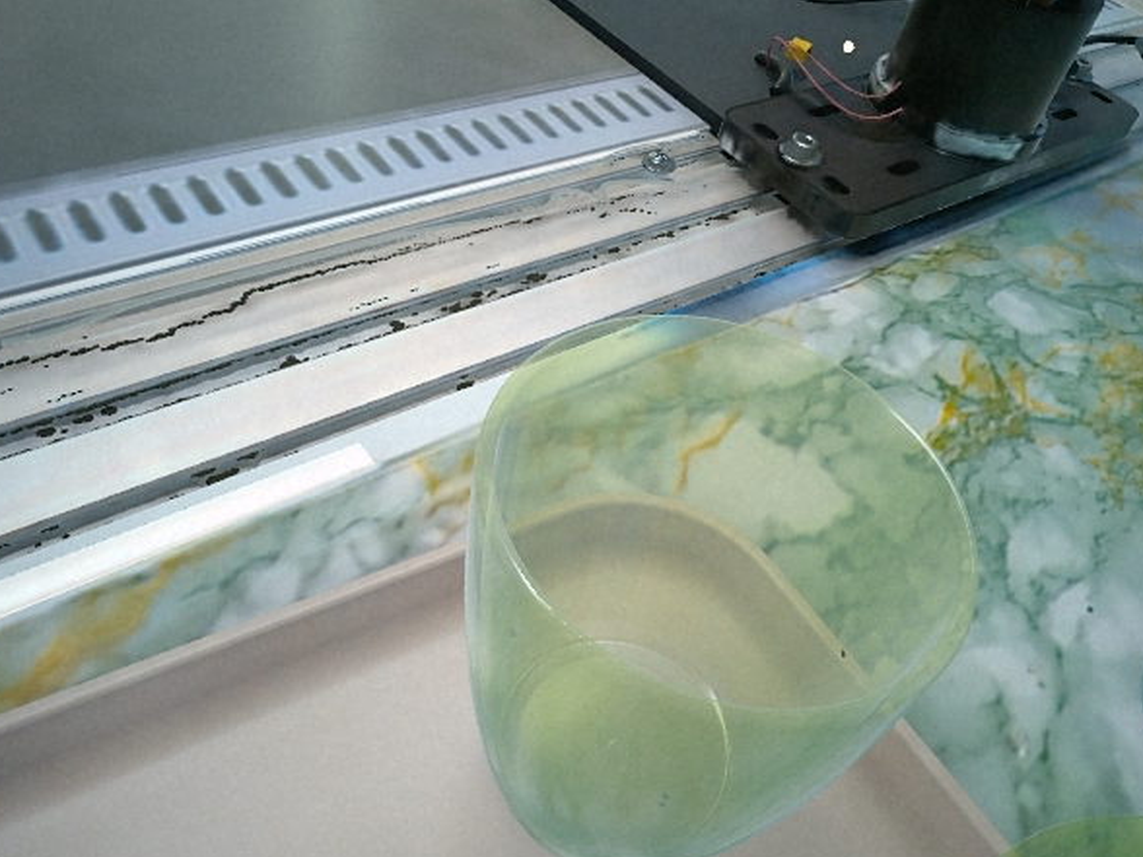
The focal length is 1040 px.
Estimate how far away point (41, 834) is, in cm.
16.9
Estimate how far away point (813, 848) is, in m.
0.193
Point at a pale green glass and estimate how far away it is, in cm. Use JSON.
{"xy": [638, 504], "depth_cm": 19.9}
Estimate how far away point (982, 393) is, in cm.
30.9
